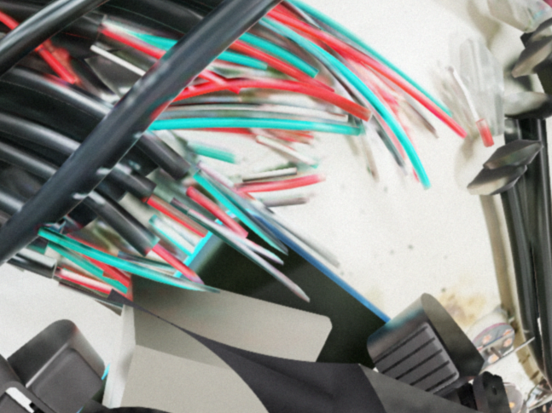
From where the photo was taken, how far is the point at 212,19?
0.065 meters

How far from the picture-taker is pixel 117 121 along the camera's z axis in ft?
0.227

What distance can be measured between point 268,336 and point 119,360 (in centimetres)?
4.3

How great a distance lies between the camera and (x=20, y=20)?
6.8cm

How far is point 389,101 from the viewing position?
8.9cm

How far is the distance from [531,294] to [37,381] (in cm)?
16.7

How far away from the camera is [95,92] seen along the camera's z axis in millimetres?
80

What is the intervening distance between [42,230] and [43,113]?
0.108ft

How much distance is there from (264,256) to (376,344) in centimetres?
4.2

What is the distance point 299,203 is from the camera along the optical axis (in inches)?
3.95

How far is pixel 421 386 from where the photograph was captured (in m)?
0.078

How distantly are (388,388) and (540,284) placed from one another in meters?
0.130

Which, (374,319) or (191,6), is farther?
(374,319)

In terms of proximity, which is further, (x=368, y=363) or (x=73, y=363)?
(x=368, y=363)

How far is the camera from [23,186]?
0.277 feet

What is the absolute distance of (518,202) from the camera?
0.097 m

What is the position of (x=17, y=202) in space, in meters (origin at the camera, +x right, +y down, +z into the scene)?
(-0.070, -0.003, 0.077)

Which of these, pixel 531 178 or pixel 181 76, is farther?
pixel 531 178

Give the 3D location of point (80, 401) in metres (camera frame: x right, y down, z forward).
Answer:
(-0.057, 0.057, 0.079)

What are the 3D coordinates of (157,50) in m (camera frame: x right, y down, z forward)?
(-0.029, -0.041, 0.080)

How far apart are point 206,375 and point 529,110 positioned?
12.1 centimetres
